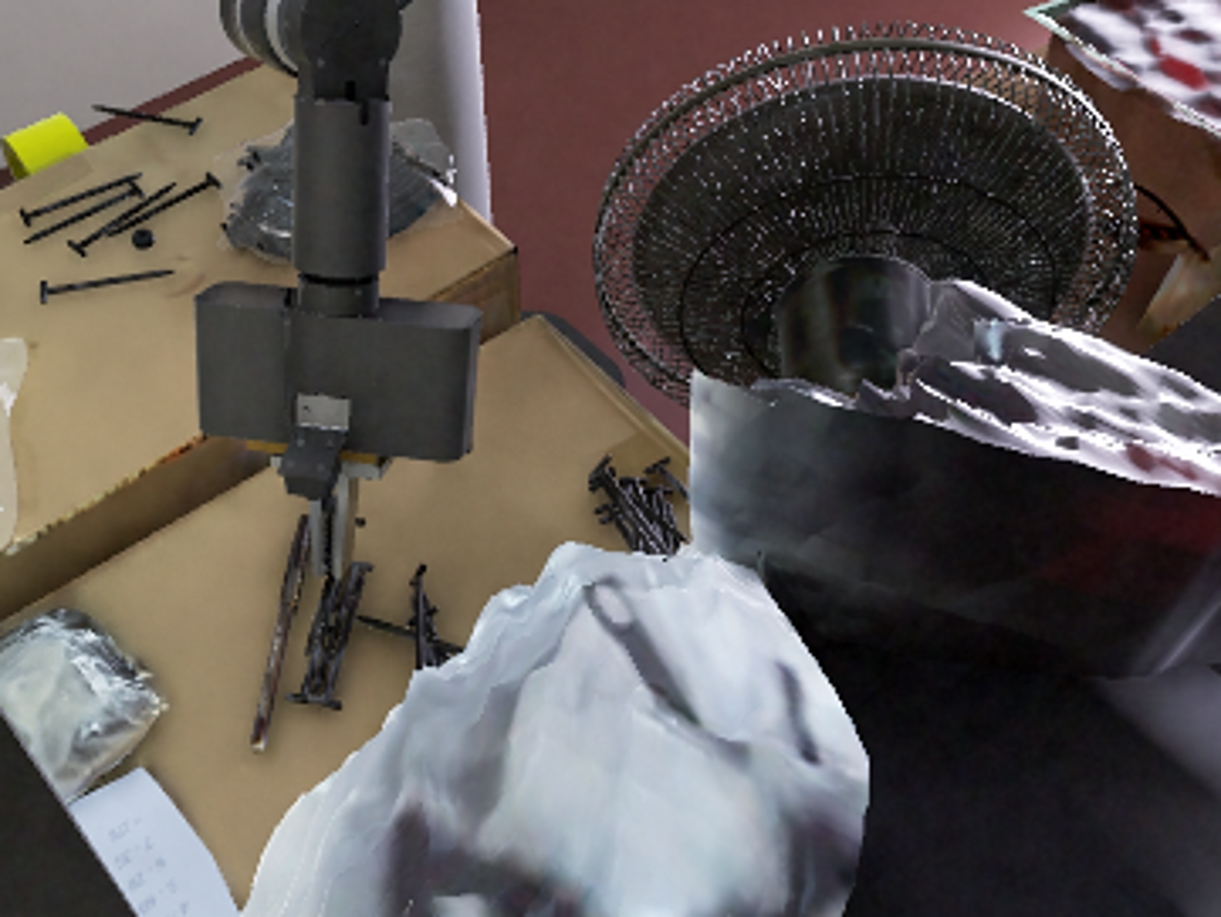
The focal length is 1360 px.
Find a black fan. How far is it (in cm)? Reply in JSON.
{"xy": [786, 164], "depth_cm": 115.6}
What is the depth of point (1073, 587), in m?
0.38
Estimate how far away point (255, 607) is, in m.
0.80
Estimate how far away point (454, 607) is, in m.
0.79
